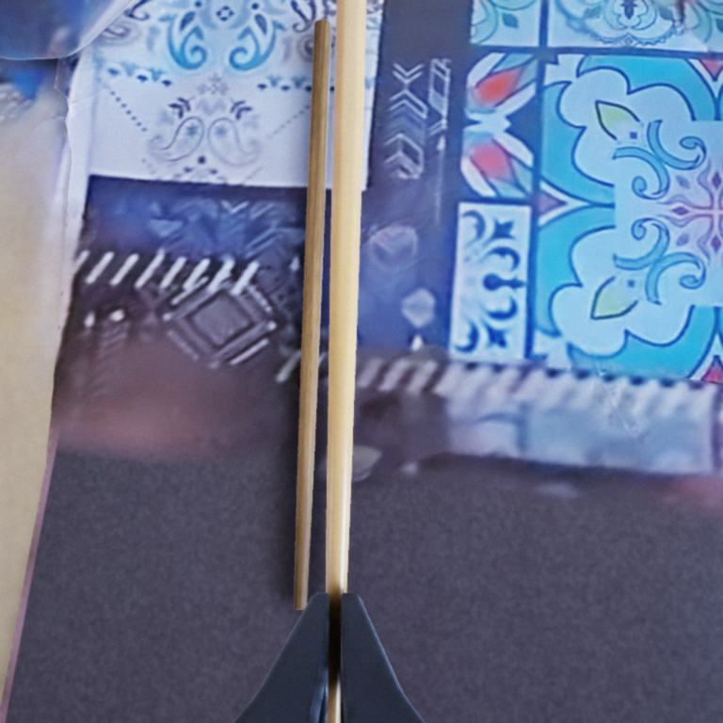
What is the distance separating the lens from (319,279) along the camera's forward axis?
197 mm

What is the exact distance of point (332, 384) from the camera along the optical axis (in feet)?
0.353

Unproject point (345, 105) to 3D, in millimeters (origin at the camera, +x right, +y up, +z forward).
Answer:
(-4, 60, 118)

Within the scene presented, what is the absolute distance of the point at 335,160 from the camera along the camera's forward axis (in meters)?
0.117

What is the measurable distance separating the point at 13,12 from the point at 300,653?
0.243 meters

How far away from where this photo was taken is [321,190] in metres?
0.202

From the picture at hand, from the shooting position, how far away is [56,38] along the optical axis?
20.1 centimetres

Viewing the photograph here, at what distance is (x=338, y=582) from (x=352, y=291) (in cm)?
6.1

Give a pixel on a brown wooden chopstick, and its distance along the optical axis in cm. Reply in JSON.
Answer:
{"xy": [306, 428], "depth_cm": 18.8}

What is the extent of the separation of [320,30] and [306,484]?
0.187 m

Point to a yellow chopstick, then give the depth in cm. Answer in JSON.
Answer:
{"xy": [348, 258], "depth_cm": 11.2}

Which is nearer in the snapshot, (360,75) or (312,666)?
(312,666)

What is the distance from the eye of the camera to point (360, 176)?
11.7 centimetres

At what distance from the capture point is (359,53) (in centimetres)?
12.1

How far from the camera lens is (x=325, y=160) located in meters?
0.205

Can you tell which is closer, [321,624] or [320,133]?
[321,624]

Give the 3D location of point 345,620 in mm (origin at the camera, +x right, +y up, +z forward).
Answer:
(-3, -45, 87)

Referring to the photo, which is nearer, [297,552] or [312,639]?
[312,639]

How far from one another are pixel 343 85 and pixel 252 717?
123 millimetres
